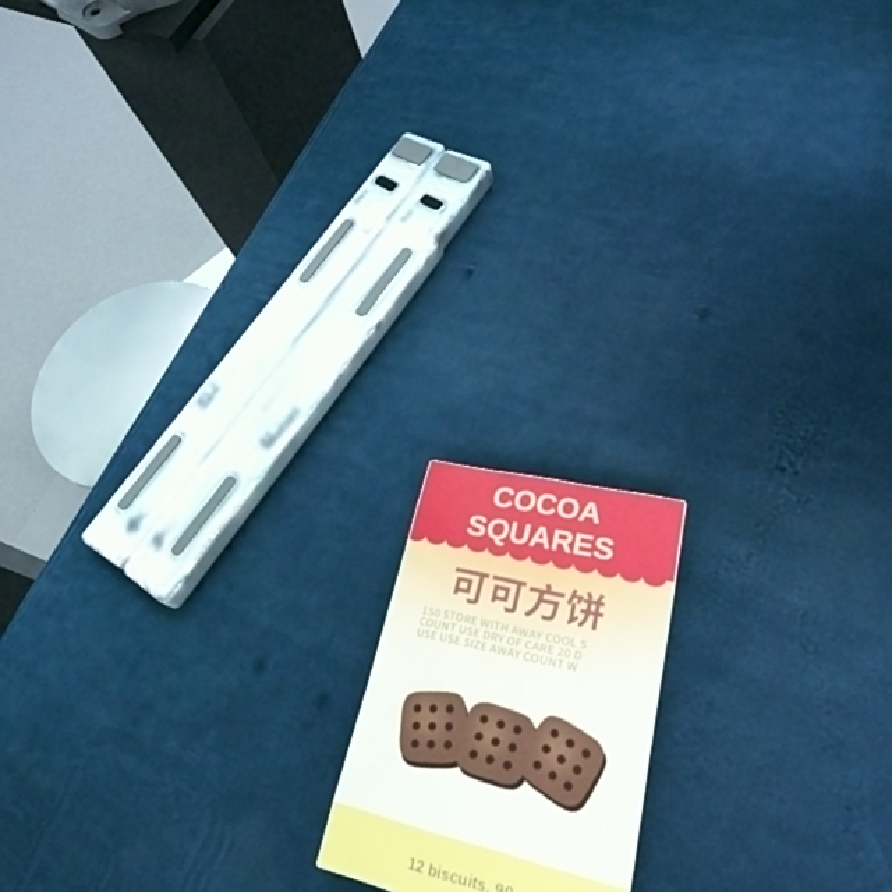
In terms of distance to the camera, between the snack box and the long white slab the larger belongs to the long white slab.
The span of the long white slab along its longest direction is 26.9 cm.
